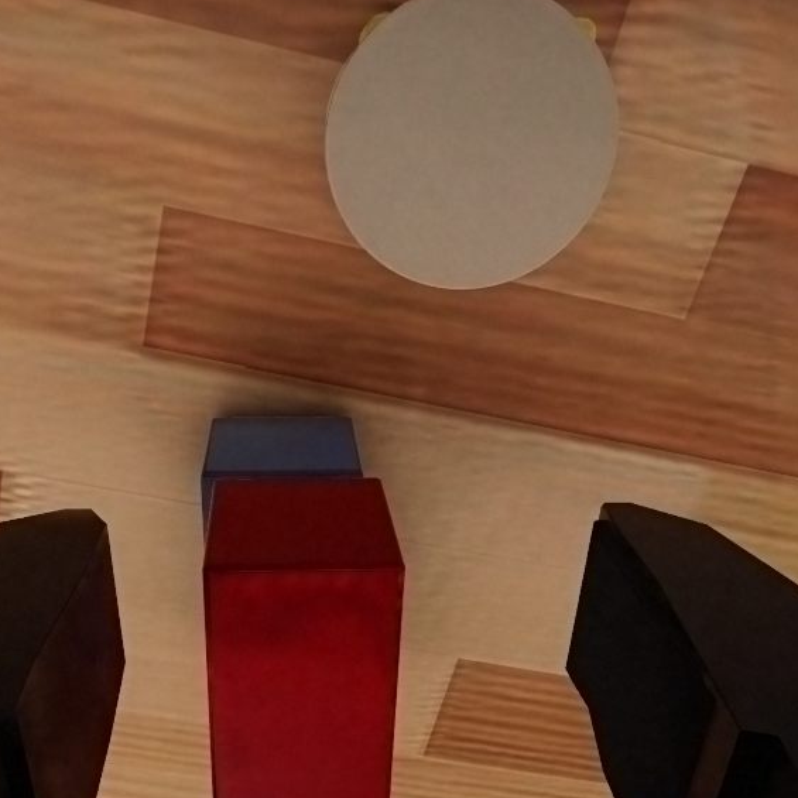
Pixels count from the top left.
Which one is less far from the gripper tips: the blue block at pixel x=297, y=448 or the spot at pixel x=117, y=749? the blue block at pixel x=297, y=448
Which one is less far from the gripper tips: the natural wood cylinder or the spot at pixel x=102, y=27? the natural wood cylinder
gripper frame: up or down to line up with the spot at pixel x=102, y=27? up
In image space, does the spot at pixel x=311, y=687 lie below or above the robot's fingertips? below
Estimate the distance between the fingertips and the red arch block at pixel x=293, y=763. 52 mm
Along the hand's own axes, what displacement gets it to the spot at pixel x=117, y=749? 51 mm to the left, 106 mm down, 70 mm forward
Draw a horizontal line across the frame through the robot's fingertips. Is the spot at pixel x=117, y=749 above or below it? below
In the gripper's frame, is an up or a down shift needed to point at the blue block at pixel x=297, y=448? down
